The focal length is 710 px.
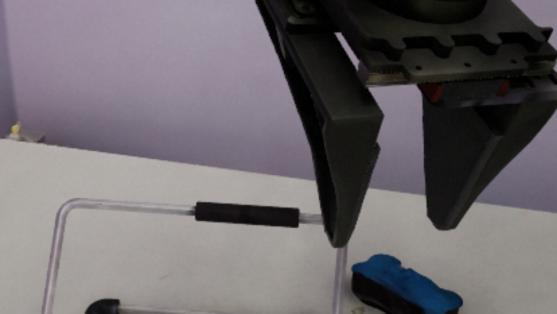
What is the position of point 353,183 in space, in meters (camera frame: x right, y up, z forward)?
(0.029, -0.010, 0.282)

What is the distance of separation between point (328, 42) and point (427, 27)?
42 millimetres

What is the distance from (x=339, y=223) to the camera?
298 mm

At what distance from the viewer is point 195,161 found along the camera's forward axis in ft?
2.45

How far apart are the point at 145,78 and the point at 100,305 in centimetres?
30.7

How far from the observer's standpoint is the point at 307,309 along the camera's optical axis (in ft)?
1.61

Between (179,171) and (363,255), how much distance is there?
0.20 meters

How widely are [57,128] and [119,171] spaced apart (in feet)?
0.47

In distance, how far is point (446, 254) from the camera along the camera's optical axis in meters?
0.56

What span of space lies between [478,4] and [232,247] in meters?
0.33

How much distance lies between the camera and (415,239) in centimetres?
57.9

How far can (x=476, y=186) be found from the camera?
1.015 ft

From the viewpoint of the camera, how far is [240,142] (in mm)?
727

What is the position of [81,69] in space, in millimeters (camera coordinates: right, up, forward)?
(-205, 91, 724)

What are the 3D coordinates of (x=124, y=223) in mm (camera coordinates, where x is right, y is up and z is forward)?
(-127, -54, 578)

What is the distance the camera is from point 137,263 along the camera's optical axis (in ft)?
1.73

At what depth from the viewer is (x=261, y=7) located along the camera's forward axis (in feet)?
1.03
